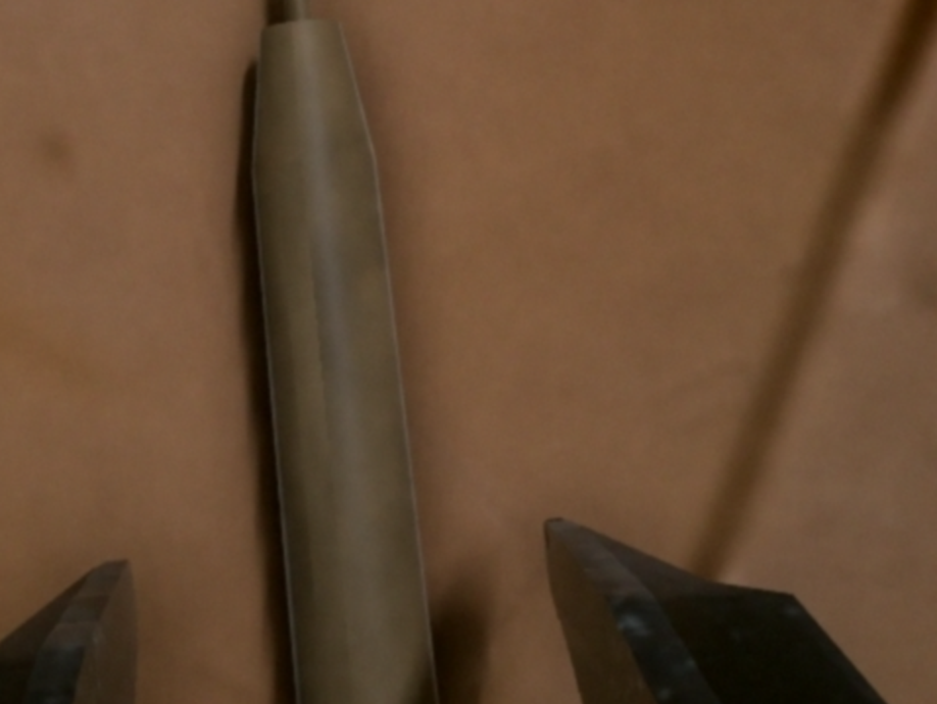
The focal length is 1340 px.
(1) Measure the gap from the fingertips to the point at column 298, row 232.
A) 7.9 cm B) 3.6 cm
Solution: B) 3.6 cm
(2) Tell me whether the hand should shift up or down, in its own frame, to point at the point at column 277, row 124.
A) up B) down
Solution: A) up
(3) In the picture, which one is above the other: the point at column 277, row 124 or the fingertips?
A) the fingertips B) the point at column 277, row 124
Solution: B) the point at column 277, row 124
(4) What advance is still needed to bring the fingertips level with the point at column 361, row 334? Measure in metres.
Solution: 0.009 m.
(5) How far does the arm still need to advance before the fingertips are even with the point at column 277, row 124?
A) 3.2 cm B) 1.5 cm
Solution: B) 1.5 cm
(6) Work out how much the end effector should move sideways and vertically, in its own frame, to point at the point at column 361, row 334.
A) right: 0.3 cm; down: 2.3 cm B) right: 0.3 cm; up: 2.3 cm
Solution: B) right: 0.3 cm; up: 2.3 cm
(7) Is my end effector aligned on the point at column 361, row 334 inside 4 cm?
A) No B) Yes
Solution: B) Yes
